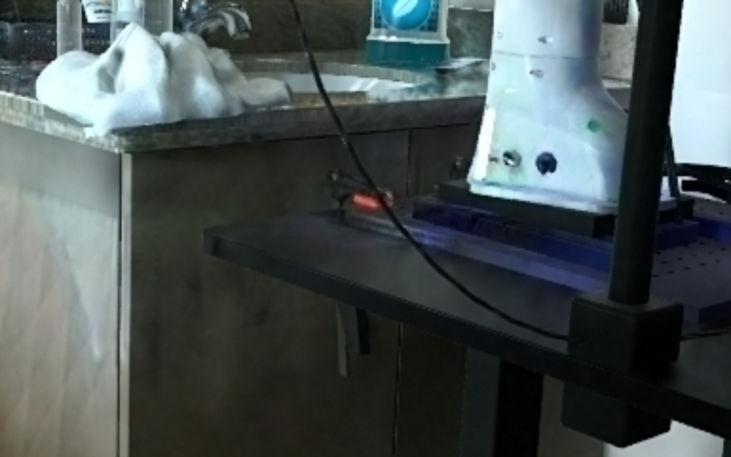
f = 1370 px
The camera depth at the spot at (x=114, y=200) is five feet.
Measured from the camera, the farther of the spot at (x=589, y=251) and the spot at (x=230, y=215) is the spot at (x=230, y=215).
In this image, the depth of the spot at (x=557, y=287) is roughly four feet.
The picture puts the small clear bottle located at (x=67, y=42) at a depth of six feet.
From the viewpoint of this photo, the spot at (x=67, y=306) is five feet away.
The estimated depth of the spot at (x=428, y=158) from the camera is six feet.
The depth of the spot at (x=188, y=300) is five feet.
